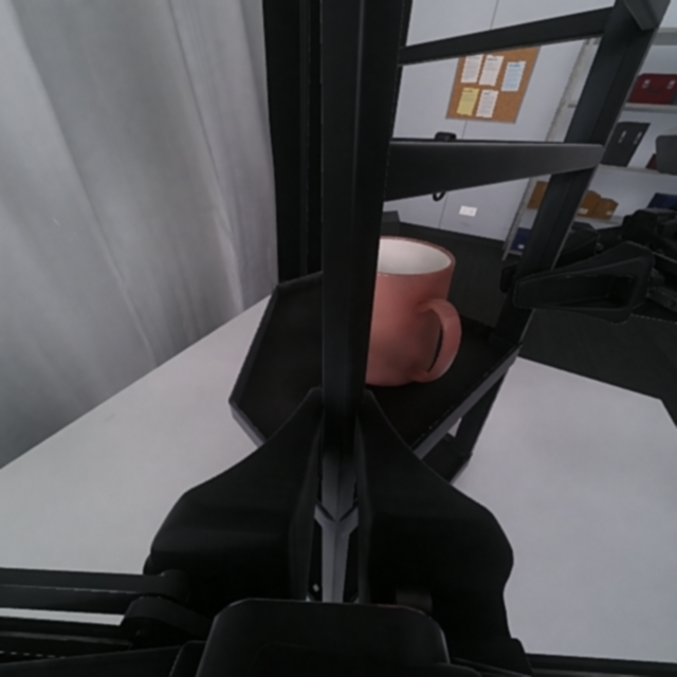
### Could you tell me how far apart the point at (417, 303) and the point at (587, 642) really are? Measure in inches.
12.7 inches

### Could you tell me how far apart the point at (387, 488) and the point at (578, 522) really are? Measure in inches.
15.9 inches

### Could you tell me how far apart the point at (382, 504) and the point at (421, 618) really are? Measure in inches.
1.1 inches

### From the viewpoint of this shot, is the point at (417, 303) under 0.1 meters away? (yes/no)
no

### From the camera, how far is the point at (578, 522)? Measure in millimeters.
328 millimeters

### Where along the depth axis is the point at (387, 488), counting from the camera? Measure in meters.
0.061 meters

